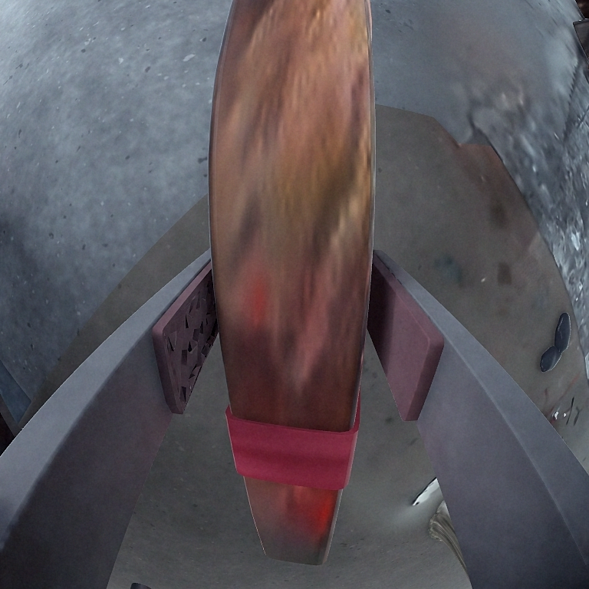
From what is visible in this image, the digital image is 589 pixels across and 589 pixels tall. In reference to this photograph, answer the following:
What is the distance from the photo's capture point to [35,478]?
1.6 cm

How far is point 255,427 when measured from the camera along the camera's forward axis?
0.062 metres

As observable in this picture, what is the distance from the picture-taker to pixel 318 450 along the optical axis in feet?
0.198

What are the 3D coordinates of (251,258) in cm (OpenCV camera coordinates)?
(-0.9, -0.7, 6.1)

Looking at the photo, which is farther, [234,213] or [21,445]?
[234,213]

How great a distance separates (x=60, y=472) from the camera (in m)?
0.020

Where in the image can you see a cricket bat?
(282, 125)

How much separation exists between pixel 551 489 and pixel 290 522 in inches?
2.75

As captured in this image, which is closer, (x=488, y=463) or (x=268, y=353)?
(x=488, y=463)

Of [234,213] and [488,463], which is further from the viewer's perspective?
[234,213]

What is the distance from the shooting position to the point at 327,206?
0.057m

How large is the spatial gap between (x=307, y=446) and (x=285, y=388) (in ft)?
0.048

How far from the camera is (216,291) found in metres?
0.063

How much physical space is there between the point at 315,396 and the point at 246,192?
46mm

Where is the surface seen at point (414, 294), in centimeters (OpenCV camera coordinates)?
(2.6, 0.0, 6.0)

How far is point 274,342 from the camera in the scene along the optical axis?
0.061 metres

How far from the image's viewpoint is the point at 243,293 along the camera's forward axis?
6.1 centimetres

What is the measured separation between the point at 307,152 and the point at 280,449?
2.57 inches
